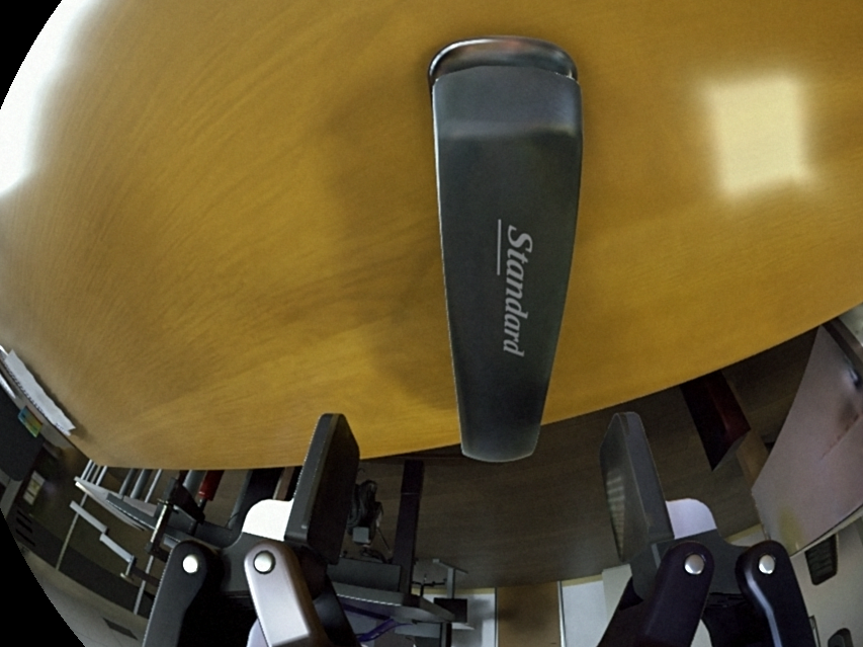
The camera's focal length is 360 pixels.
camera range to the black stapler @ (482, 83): 64 mm
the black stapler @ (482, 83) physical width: 28 mm
